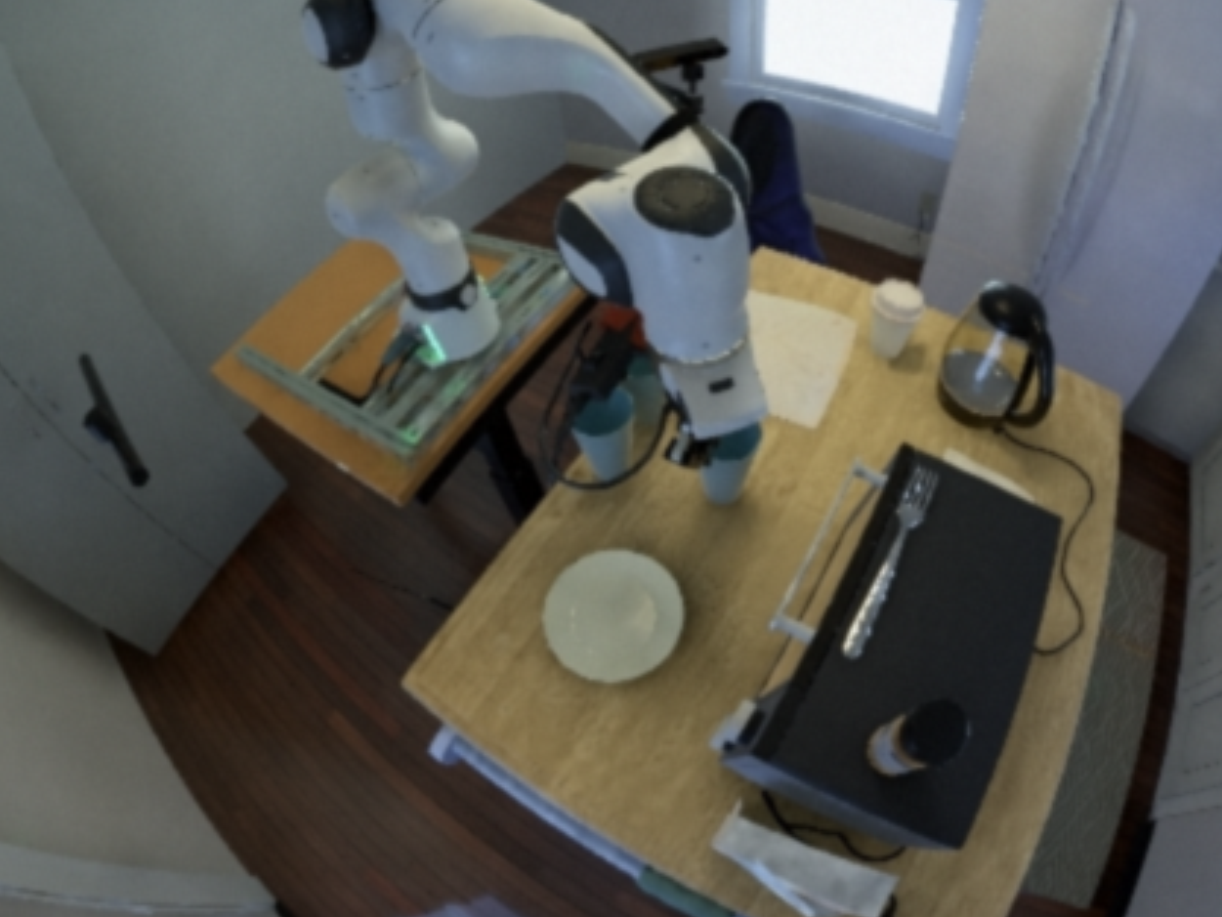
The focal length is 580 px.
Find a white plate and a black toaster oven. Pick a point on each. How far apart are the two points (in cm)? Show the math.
White plate: pixel (631, 616), depth ≈ 69.1 cm
Black toaster oven: pixel (959, 616), depth ≈ 46.9 cm
Gap in the image plane ≈ 31.5 cm
Depth gap = 69.1 − 46.9 = 22.2 cm
Straight-line distance = √(gap in the image plane² + depth gap²) = √(31.5² + 22.2²) = 38.5 cm
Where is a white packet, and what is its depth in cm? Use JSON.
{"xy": [824, 883], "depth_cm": 37.0}
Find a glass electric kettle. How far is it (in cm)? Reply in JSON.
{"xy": [994, 382], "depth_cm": 74.0}
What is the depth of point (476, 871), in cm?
119.5
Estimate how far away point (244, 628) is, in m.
1.591
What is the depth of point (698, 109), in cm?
93.9
